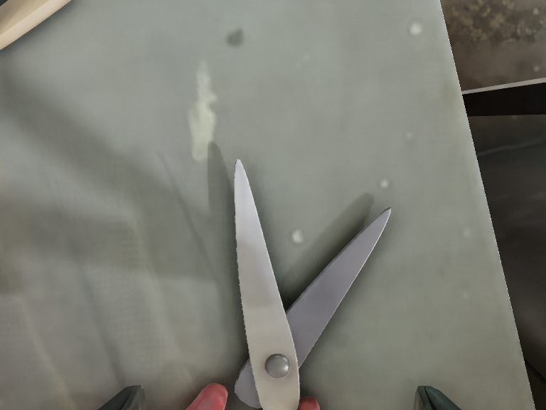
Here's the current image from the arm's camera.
Which one is closer up, pixel (427, 213) or pixel (502, 93)?
Pixel (427, 213)

What's the distance to the red scissors at pixel (278, 371) from the camera position? No need to be exact.
12 centimeters

How far is it from pixel (367, 355) over to pixel (335, 374)? No need to be exact.
1 centimeter

Find the real distance, not the image one, between pixel (427, 213) and the red scissors at pixel (278, 371). No need to be exact.
5 centimeters

